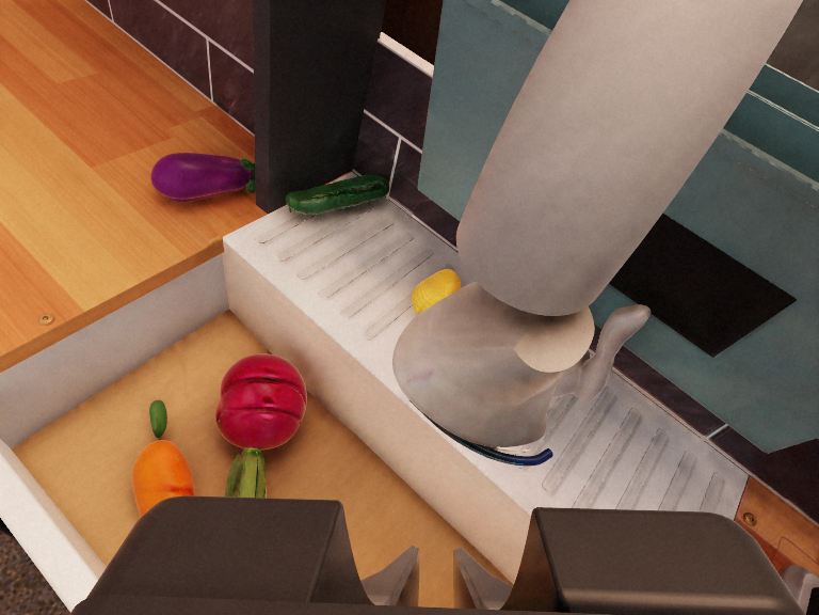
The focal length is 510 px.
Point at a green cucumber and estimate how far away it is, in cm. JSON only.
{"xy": [325, 202], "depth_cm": 32.8}
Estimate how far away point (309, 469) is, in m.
0.324
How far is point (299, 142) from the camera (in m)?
0.310
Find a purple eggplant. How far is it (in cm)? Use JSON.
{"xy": [182, 174], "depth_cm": 29.9}
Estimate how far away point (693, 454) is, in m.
0.293
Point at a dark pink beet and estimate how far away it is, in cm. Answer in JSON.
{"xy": [277, 388], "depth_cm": 29.0}
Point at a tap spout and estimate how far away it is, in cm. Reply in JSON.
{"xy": [562, 201], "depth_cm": 6.7}
